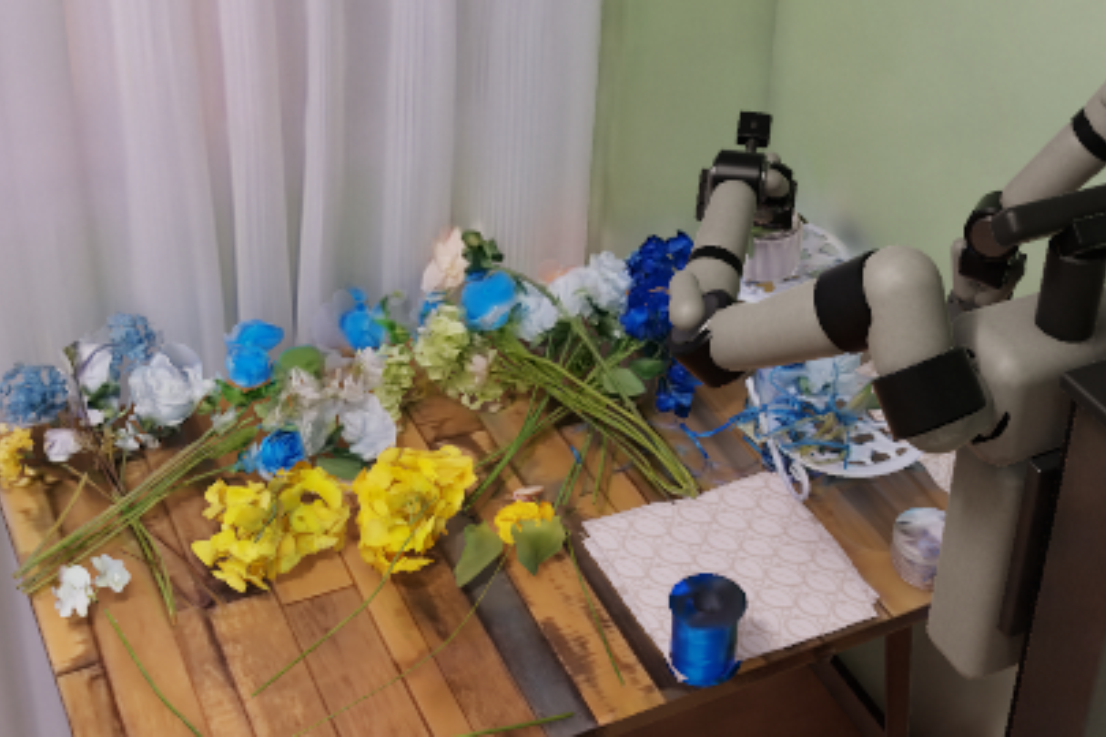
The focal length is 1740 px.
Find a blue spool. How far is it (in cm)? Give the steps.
Pixel: (695, 642)
Edge pixels: (701, 687), (710, 573)
Apparent size = √((710 - 701)² + (687 - 573)²) = 114 px
True size ≈ 12.5 cm
Depth = focal length × true size / apparent size = 1740 × 12.5 / 114 = 190.8 cm
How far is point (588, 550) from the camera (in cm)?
214.1
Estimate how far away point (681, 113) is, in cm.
267.1
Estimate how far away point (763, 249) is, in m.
2.358
